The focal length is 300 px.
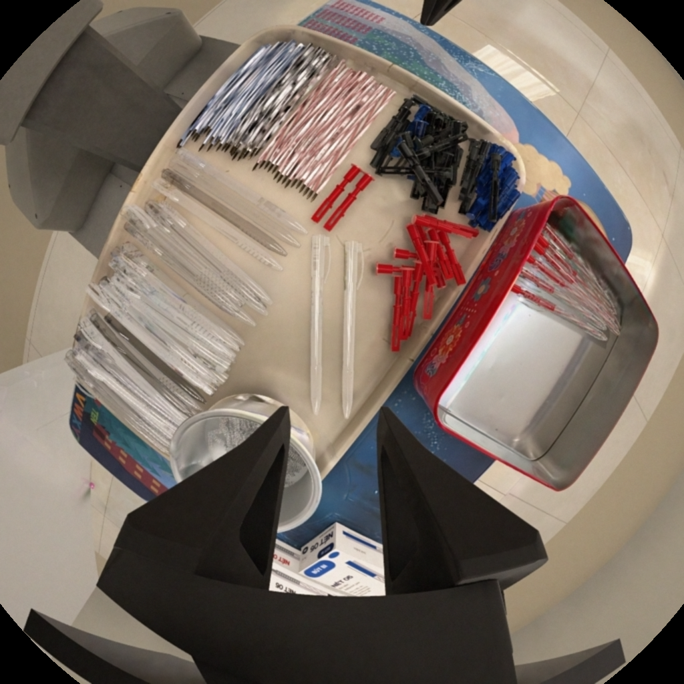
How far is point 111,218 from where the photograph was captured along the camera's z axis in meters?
0.406

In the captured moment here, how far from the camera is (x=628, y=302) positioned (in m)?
0.184

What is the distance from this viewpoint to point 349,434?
231 mm

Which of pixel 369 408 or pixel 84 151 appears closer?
pixel 369 408

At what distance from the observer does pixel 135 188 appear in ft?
0.602

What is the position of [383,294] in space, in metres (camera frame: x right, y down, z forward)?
(0.031, -0.035, 0.219)

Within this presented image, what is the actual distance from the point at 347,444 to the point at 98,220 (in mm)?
601

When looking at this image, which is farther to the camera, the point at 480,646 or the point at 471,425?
the point at 471,425

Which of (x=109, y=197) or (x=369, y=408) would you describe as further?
(x=109, y=197)

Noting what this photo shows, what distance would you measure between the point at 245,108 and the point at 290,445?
0.922 feet

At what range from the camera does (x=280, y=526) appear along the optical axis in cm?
19.6

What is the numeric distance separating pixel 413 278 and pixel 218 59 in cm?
57.9

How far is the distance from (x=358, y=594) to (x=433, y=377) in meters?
0.280

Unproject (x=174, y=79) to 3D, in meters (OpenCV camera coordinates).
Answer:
(-0.322, -0.505, 0.345)

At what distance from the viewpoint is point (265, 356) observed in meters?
0.229

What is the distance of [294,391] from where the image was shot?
236 mm

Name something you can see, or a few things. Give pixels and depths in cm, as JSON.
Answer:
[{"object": "red striped ink refill", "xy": [359, 128], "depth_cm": 18.6}, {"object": "red push button", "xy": [406, 286], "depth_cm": 20.5}, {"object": "clear pen barrel", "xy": [208, 325], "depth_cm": 20.6}]

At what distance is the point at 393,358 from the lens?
22.8cm
